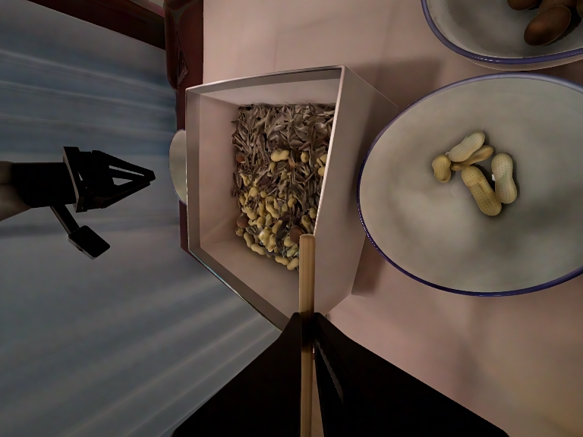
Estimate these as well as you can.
Give the range difference of point (x=102, y=339) relative to the peanut located at (x=502, y=193). Tell me briefly. -> Just about 0.452 m.
Give the range difference of point (x=562, y=206) relative to point (x=307, y=435). Tell me briefly. -> Just about 0.029 m.
Give the range difference of point (x=168, y=68) relative to point (x=361, y=171). Tell me briefly. -> Just about 0.315 m.
please estimate depth for point (x=345, y=191)
Tell me briefly. -> Close to 0.184 m.
